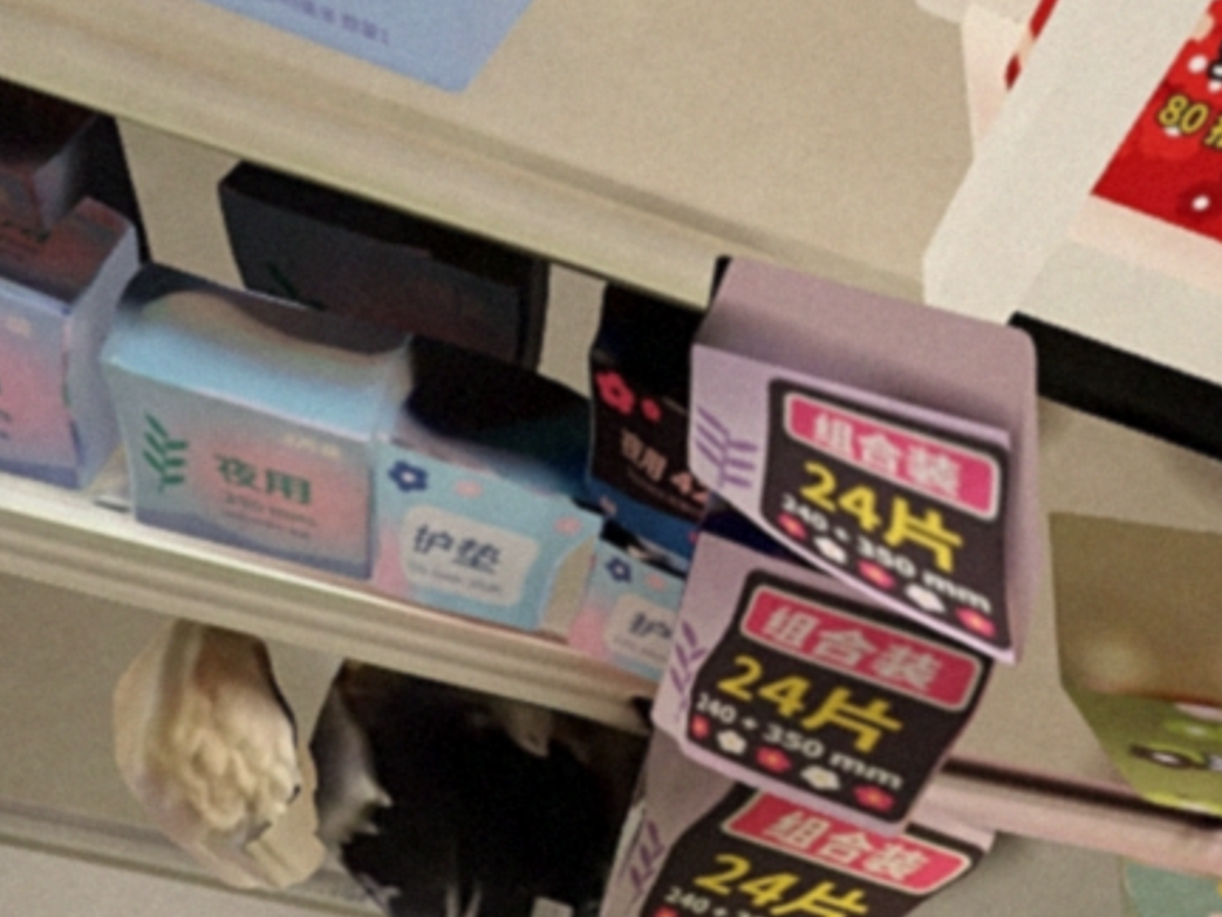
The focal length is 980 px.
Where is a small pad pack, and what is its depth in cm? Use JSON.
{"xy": [479, 448], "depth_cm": 48.4}
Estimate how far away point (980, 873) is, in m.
1.028
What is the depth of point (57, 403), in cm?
47.0
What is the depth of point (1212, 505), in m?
0.815
